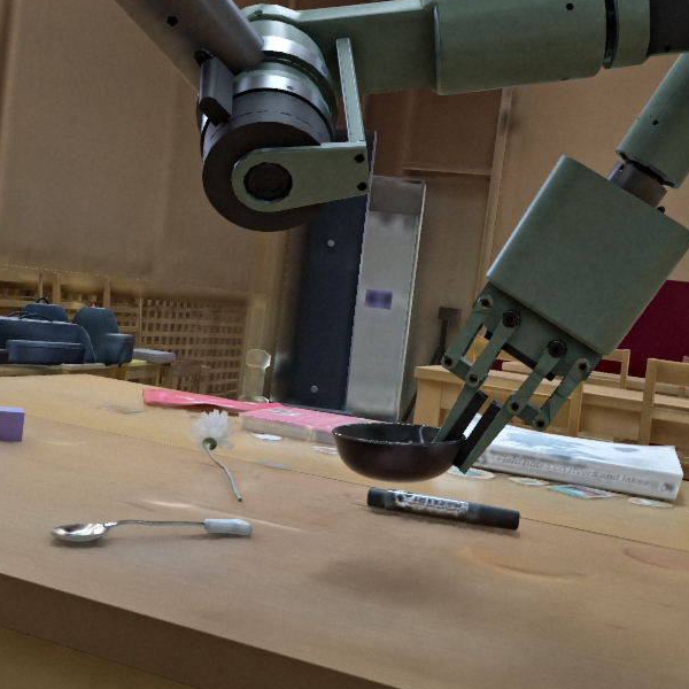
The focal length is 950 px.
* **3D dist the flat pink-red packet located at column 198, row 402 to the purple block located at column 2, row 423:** 430mm
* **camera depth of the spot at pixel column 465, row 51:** 533mm
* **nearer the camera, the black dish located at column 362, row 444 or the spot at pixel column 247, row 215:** the spot at pixel column 247, row 215
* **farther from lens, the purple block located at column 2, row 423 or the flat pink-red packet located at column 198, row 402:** the flat pink-red packet
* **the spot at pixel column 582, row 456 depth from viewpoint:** 1109mm
